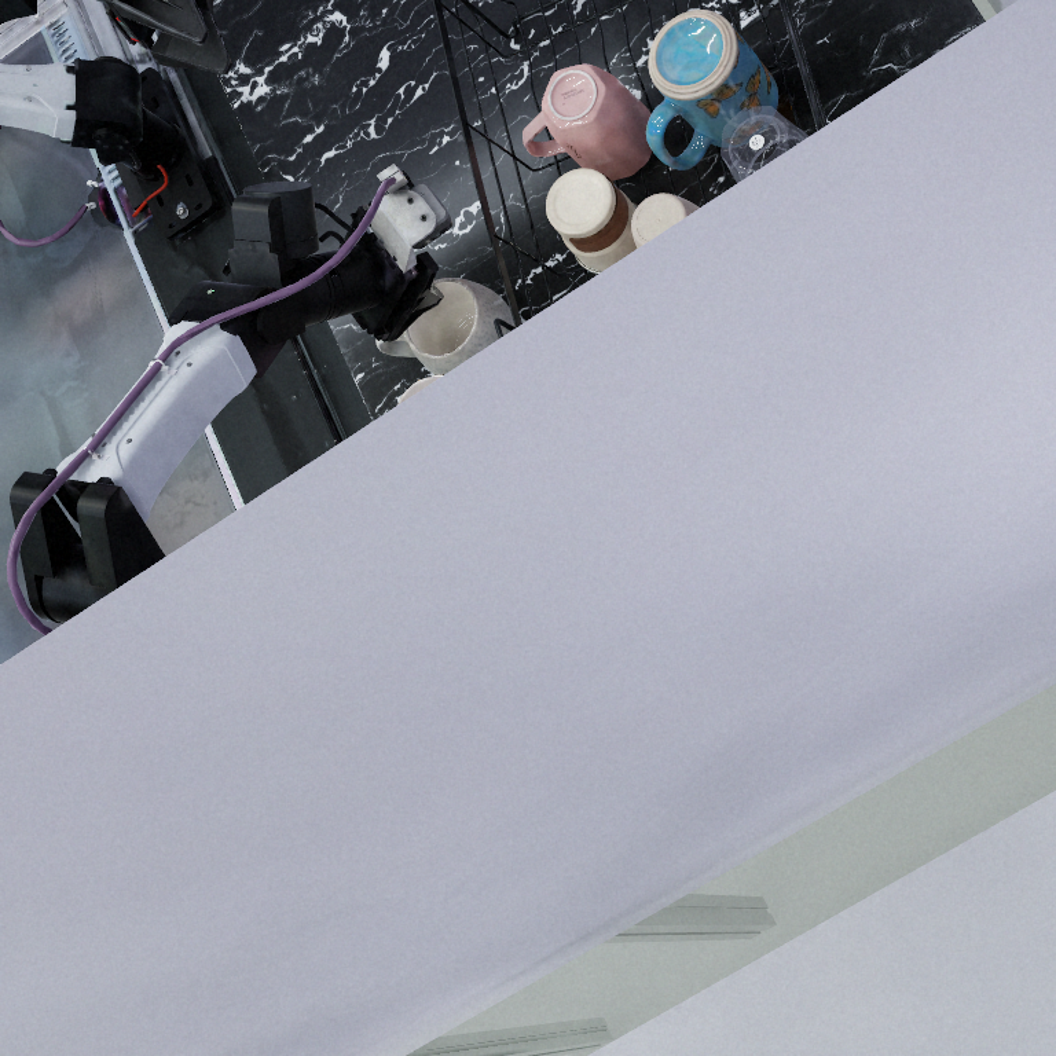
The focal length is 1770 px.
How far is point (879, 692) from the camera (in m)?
1.320
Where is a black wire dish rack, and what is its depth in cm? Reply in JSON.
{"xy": [447, 52], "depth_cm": 163.1}
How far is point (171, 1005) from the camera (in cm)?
120.1
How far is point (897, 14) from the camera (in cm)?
165.3
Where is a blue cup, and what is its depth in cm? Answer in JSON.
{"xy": [706, 70], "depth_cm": 155.2}
